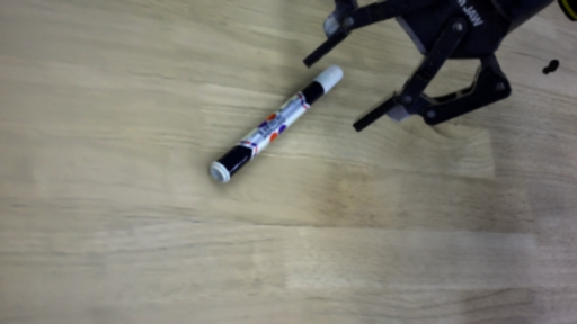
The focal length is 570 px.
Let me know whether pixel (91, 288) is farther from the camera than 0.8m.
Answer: No
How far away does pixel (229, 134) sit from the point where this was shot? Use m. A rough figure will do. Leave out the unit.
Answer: 0.41
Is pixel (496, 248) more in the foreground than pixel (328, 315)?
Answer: No
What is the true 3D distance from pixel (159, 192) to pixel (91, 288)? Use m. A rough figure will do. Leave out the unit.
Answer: 0.07
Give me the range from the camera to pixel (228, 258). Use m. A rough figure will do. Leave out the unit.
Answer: 0.38
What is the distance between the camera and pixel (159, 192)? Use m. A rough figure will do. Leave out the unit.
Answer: 0.37
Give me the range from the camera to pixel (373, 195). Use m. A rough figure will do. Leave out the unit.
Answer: 0.46
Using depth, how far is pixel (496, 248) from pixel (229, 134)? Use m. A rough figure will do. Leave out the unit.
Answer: 0.27
